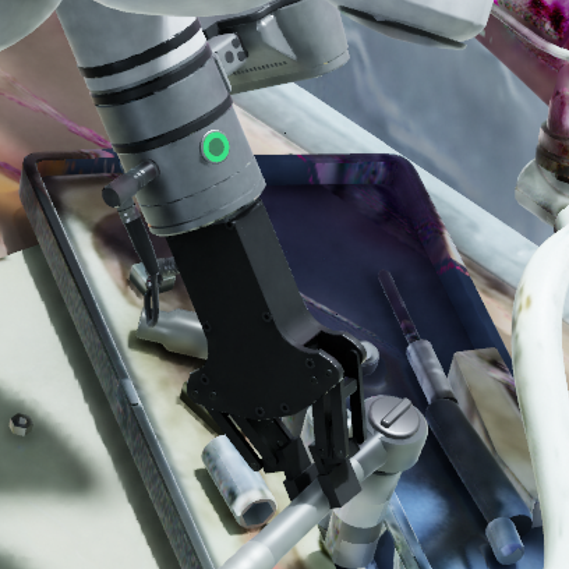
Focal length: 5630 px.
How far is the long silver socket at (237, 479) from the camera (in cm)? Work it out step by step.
Actual size ≈ 4.9 cm
Opposite edges: (214, 438), (264, 524)
Size in pixels = sqrt((264 - 214)^2 + (524 - 438)^2) = 99 px
Depth = focal length * actual size / size in pixels = 5630 * 4.9 / 99 = 278.7 cm
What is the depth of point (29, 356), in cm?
275.3
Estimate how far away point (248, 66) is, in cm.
256.4
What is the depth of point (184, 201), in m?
2.50
